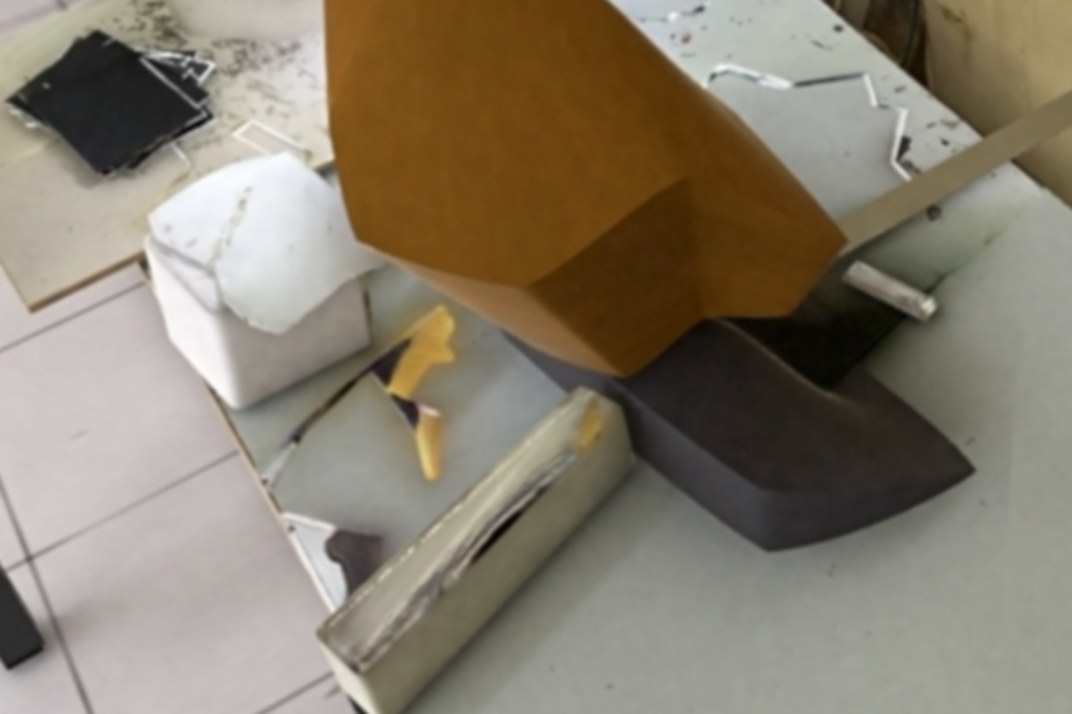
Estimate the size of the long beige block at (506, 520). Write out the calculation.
Physical span ≈ 19.2 cm
Opposite edges: (341, 686), (620, 408)
Apparent span = √((620 - 341)² + (686 - 408)²) = 394 px
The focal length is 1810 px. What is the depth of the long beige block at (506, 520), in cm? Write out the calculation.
Distance from the camera = focal length · physical span / apparent span = 1810 · 19.2 / 394 = 88.2 cm
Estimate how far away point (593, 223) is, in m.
0.848
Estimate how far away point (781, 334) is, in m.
1.021
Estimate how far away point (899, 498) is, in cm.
91.9
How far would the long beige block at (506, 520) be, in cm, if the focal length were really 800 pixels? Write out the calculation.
Distance from the camera = focal length · physical span / apparent span = 800 · 19.2 / 394 = 39.0 cm
